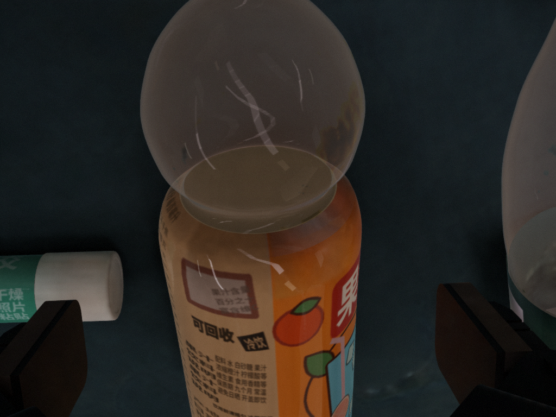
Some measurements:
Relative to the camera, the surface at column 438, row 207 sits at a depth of 0.222 m.
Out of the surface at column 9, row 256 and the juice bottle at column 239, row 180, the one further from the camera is the surface at column 9, row 256.
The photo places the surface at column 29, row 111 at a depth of 0.193 m.
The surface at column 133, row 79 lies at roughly 0.188 m from the camera.
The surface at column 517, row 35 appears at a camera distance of 0.185 m.
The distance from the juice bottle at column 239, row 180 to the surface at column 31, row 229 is 0.113 m.
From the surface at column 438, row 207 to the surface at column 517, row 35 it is 0.066 m.
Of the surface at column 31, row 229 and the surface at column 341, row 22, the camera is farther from the surface at column 31, row 229.
